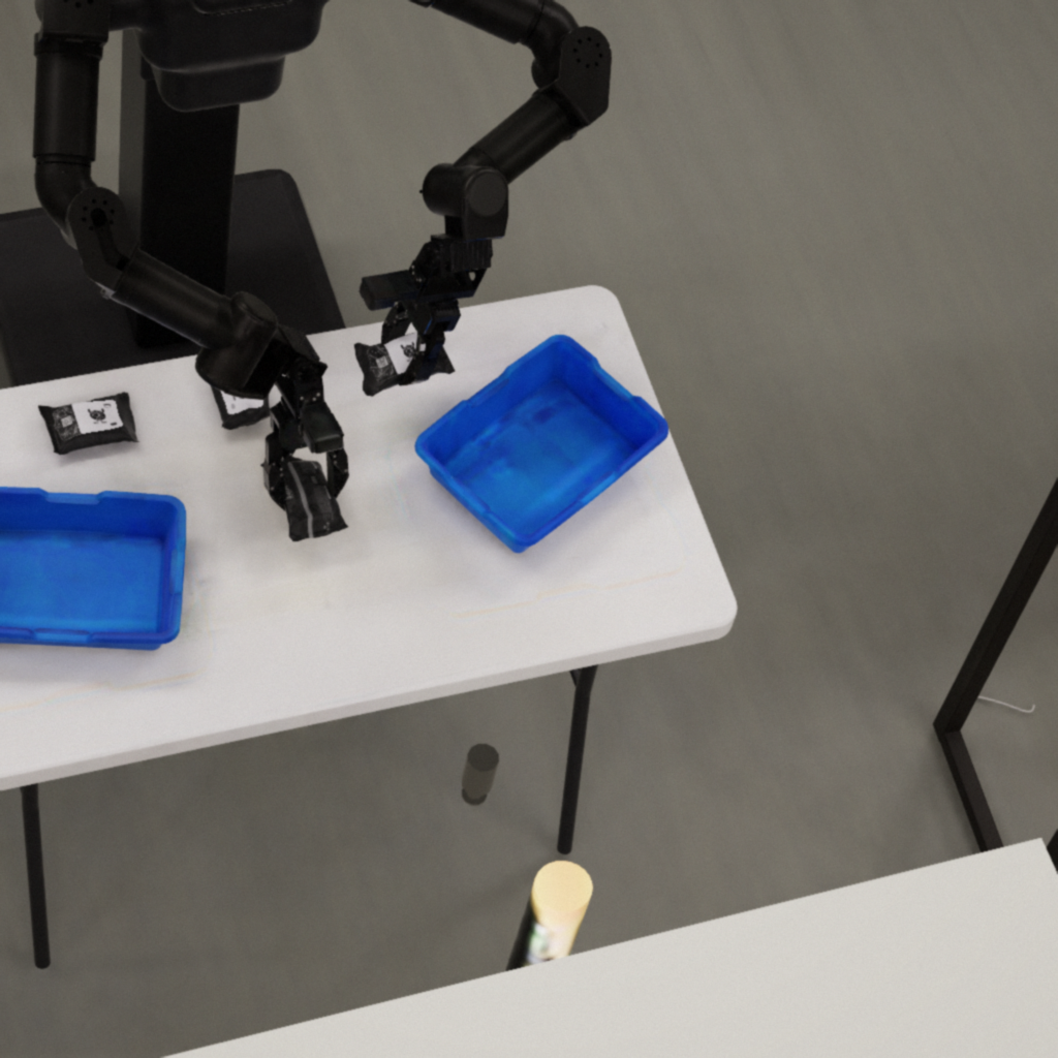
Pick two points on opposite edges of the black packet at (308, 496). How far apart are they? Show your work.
Real span ~ 7.2 cm
Edge pixels: (284, 501), (331, 492)
Span in pixels = sqrt((331 - 284)**2 + (501 - 492)**2) = 48 px
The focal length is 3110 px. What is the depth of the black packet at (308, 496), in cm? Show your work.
Depth = focal length * real span / span in pixels = 3110 * 7.2 / 48 = 466.5 cm
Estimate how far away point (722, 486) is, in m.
5.534
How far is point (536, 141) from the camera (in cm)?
434.1
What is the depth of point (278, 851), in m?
5.037
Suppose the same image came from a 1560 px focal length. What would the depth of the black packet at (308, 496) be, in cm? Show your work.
Depth = focal length * real span / span in pixels = 1560 * 7.2 / 48 = 234.0 cm
